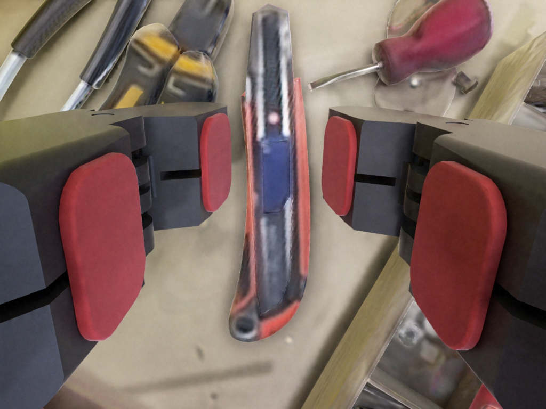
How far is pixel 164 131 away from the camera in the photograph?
120 millimetres

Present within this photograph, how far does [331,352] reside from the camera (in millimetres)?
193

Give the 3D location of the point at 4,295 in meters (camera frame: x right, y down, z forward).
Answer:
(-0.038, 0.013, 0.055)

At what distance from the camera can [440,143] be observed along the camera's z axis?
8.3 centimetres

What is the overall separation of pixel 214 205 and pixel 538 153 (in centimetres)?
9.8

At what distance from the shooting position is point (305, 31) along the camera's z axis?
0.198 metres

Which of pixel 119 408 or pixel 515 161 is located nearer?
pixel 515 161

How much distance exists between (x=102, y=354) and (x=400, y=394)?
0.141 metres

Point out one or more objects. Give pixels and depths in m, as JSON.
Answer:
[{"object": "short metal fastener", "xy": [463, 82], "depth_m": 0.192}, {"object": "red stubby screwdriver", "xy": [431, 51], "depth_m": 0.177}, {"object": "utility knife", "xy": [273, 152], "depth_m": 0.178}]

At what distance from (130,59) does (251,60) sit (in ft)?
0.178

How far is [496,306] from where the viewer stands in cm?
6.4

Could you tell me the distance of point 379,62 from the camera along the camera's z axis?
0.185m

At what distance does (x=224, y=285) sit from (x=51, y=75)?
13.7 centimetres

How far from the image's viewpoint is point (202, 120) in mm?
126

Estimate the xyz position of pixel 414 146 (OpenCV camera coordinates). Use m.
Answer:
(0.040, -0.017, 0.110)

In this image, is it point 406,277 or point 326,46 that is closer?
point 406,277

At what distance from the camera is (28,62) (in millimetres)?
193

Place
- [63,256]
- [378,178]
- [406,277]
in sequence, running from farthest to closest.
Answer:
[406,277] → [378,178] → [63,256]
